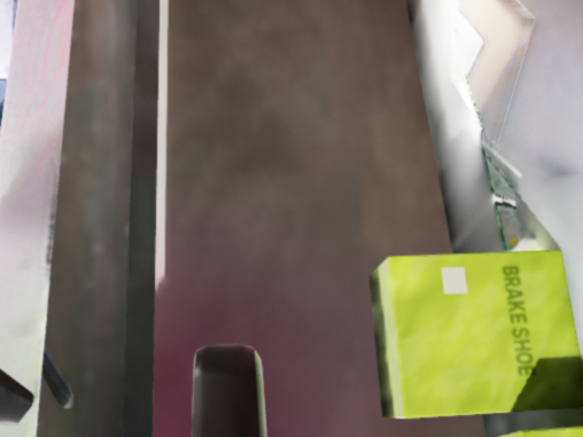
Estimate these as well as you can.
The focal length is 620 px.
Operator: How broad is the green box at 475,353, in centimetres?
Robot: 15.1 centimetres
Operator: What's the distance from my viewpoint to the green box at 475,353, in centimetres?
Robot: 45.8 centimetres
